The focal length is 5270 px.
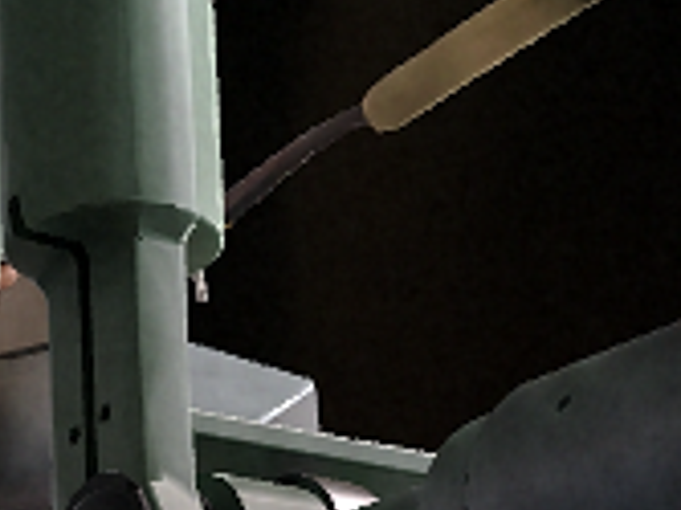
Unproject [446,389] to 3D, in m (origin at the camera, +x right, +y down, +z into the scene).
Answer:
(0.059, 0.074, 2.916)

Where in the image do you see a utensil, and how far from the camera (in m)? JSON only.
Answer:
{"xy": [556, 2], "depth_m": 1.882}

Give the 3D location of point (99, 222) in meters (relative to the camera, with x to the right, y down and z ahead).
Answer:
(-0.066, -0.009, 1.444)

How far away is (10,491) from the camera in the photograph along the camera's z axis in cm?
189.0

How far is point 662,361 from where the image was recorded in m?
1.26

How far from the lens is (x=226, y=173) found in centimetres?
286.2

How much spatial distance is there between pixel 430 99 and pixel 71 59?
45.4 centimetres

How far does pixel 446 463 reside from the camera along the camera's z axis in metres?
1.34

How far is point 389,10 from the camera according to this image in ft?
9.25

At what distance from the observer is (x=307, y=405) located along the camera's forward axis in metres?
1.98

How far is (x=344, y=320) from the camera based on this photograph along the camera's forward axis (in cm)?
294.4

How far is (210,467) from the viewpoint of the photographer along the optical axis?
1460mm
